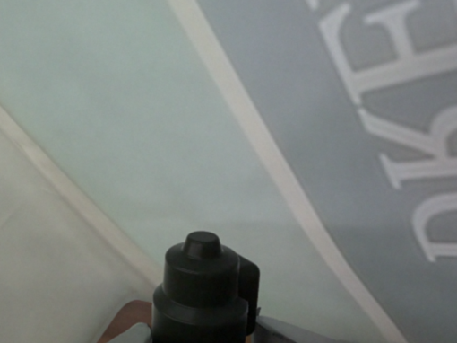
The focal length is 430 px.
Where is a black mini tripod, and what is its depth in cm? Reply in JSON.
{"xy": [200, 271], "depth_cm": 7.7}
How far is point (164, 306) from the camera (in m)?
0.08
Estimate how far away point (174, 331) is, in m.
0.08
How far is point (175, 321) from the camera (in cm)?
7.8
